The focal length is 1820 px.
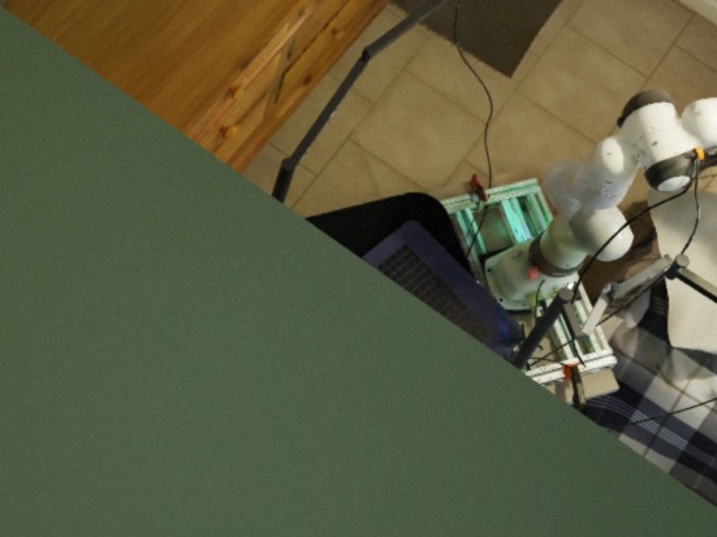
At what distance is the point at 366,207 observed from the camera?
13.652ft

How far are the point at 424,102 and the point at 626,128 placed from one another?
1.682 meters

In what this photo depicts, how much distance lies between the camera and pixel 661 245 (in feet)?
14.474

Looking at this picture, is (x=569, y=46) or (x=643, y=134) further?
(x=569, y=46)

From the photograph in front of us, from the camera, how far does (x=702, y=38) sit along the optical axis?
18.657 feet

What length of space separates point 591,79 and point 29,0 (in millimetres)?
1944

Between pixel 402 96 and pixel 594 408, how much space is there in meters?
1.287

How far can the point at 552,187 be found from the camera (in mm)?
4025

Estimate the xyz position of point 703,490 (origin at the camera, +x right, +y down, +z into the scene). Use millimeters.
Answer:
(873, 563, 4610)

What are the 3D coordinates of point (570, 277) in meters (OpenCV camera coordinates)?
(0.495, 0.021, 4.237)

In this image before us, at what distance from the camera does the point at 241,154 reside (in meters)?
5.105

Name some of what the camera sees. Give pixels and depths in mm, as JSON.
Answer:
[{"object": "dresser drawer", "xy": [333, 26], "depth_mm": 5101}]

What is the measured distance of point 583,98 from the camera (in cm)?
551.0

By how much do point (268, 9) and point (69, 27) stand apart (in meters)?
0.484

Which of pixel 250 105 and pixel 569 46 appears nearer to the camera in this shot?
pixel 250 105

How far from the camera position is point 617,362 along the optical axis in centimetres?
448.7

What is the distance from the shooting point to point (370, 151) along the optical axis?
5296 millimetres

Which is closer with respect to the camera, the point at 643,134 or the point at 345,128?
the point at 643,134
